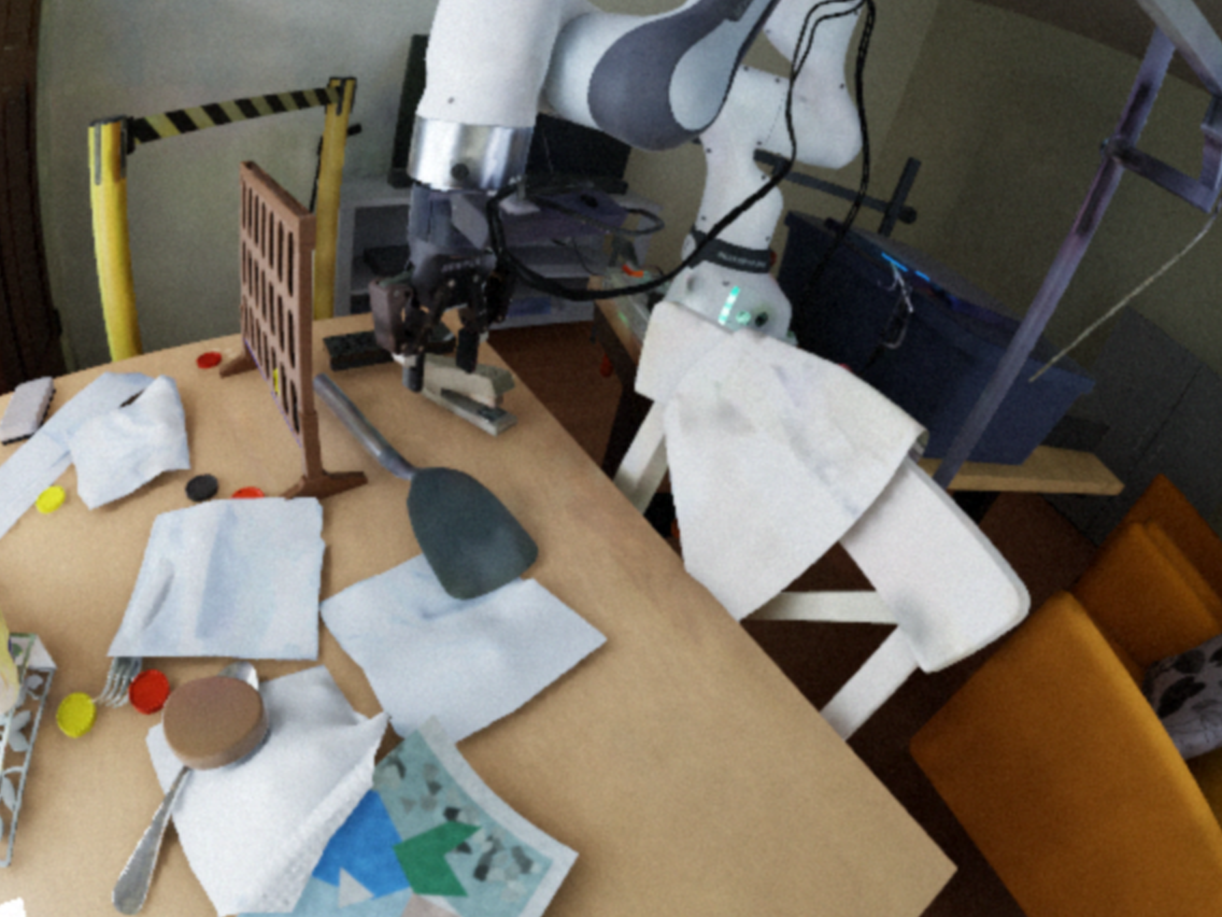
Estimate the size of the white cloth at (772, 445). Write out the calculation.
Real size ≈ 20.7 cm
Opposite edges: (679, 536), (849, 371)
Apparent size = sqrt((849 - 679)^2 + (536 - 371)^2) = 237 px
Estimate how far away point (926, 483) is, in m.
0.441
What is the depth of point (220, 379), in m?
0.561
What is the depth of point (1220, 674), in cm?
86.0
